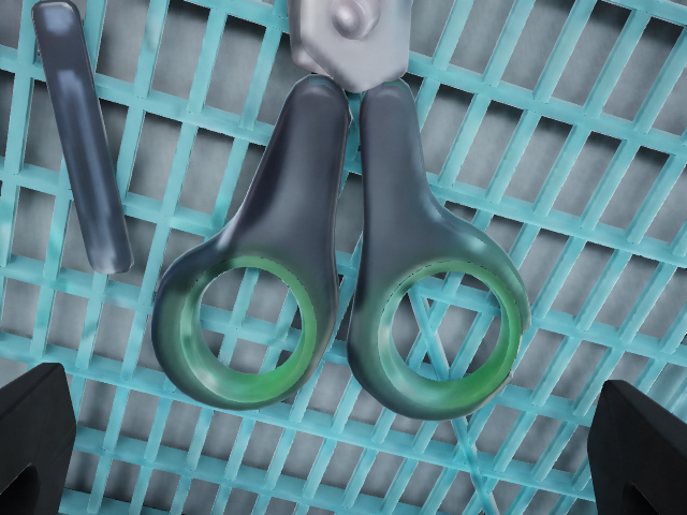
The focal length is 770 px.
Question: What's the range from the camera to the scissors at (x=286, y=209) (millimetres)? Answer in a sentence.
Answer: The scissors at (x=286, y=209) is at a depth of 119 mm.

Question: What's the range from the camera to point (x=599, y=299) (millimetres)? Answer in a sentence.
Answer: Point (x=599, y=299) is at a depth of 135 mm.

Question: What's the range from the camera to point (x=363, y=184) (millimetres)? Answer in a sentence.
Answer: Point (x=363, y=184) is at a depth of 119 mm.

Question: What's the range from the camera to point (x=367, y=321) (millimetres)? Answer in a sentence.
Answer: Point (x=367, y=321) is at a depth of 130 mm.

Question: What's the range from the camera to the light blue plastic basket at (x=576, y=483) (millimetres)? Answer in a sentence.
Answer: The light blue plastic basket at (x=576, y=483) is at a depth of 156 mm.

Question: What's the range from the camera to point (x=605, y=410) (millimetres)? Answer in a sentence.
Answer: Point (x=605, y=410) is at a depth of 112 mm.

